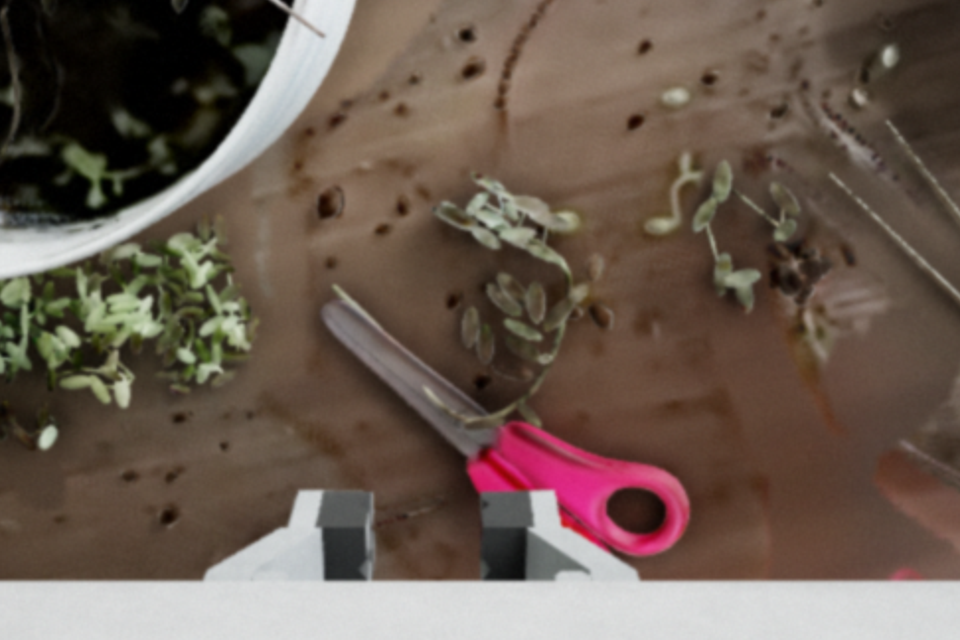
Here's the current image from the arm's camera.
(1) Approach-axis distance from fingertips to the spot at pixel (267, 87), please. In mm, please.
Solution: 27 millimeters
(2) Tell me how to nudge the arm so it's aiming right at the succulent stem near (542, 218). In mm, please.
Solution: 30 millimeters right, 36 millimeters up
(3) The gripper must shift which way to line up with the pink handled scissors near (524, 451), left or right?
Solution: right
(4) Is the spot at pixel (174, 324) within 40 millimeters of the gripper's line of approach?
Solution: no
(5) The spot at pixel (267, 87) relative to the end effector axis, up/down, as seen from the wrist camera in mm?
Solution: 82 millimeters up
